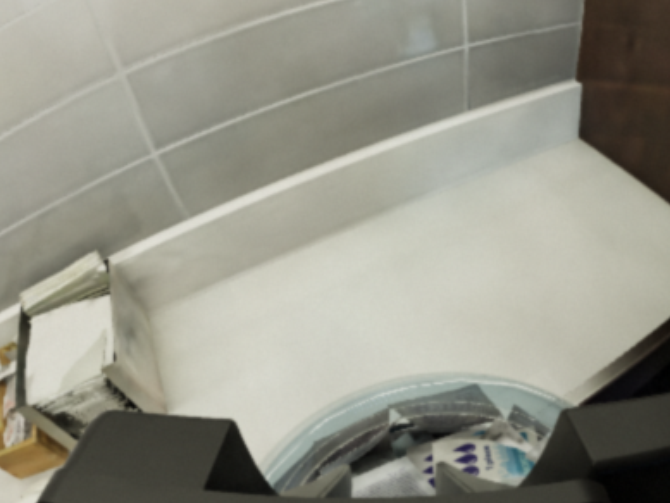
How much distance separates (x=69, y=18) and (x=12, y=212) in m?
0.230

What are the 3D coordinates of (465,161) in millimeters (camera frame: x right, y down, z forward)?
(184, -129, 635)

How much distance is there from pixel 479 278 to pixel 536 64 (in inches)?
13.24

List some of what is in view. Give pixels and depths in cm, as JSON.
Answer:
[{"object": "metal napkin holder", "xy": [147, 391], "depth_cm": 45.6}, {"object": "folded napkins", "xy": [74, 290], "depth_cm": 49.9}]

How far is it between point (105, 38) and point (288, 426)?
0.427 m

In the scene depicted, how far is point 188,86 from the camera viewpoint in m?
0.456

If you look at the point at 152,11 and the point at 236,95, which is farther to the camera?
the point at 236,95

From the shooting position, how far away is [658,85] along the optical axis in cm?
48.4

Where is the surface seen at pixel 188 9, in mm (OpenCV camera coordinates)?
(-149, -236, 403)

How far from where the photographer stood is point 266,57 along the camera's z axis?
46.8 centimetres

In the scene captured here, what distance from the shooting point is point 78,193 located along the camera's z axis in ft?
1.569

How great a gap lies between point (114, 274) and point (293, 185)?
245 mm

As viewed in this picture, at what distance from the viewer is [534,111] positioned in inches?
24.65

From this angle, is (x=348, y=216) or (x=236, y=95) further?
(x=348, y=216)

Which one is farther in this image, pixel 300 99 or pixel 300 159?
pixel 300 159

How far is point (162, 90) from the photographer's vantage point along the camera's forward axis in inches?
17.61

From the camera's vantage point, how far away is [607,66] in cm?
55.9

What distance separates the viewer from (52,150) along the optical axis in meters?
0.435
